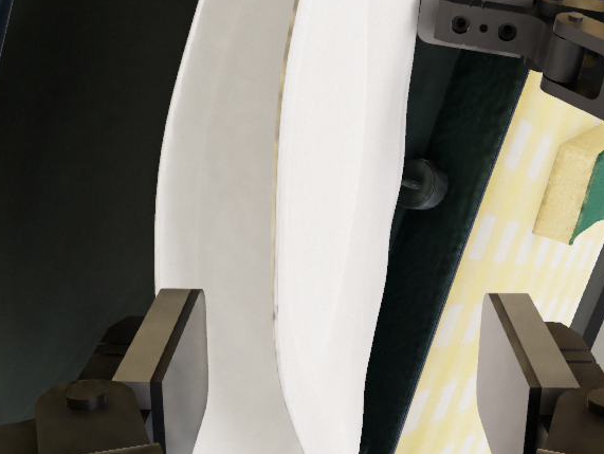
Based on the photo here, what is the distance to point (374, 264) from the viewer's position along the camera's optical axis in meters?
0.34

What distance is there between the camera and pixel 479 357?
15.8 centimetres

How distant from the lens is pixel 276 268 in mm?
162

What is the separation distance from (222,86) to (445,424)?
46.8 cm

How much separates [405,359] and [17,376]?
215mm

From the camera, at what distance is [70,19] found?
20.2cm

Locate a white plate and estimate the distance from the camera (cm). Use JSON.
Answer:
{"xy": [348, 203], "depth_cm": 29.0}

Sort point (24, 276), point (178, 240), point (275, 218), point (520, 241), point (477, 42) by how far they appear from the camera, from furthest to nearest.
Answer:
point (520, 241)
point (477, 42)
point (24, 276)
point (178, 240)
point (275, 218)

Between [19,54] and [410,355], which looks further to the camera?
[410,355]

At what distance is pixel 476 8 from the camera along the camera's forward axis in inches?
12.63

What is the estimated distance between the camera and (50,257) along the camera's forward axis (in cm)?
22.2

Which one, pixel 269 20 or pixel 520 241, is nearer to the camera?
pixel 269 20

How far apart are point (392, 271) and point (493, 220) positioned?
0.16 m

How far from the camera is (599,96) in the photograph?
297 millimetres

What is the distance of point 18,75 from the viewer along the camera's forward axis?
19.4 cm

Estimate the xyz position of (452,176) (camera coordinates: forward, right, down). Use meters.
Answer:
(0.397, 0.063, -0.021)

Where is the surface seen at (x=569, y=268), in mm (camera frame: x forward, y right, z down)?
(797, 229, 35)

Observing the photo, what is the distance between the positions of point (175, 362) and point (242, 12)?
10.3cm
